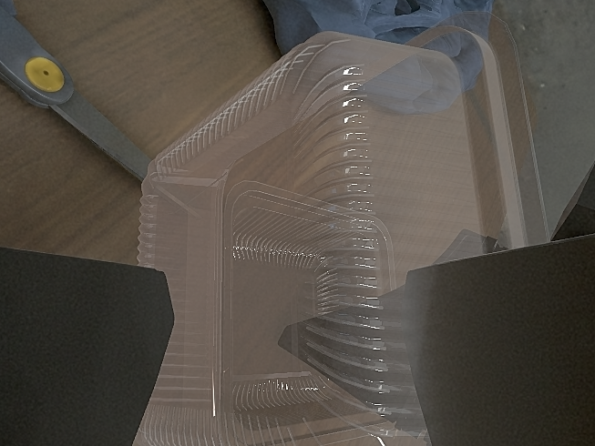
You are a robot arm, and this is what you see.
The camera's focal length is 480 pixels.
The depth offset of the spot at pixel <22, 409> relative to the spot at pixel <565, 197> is -77.8 cm.
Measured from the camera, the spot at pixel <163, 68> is 26.9 cm away.
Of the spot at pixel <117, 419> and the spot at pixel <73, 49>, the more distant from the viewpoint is the spot at pixel <73, 49>.
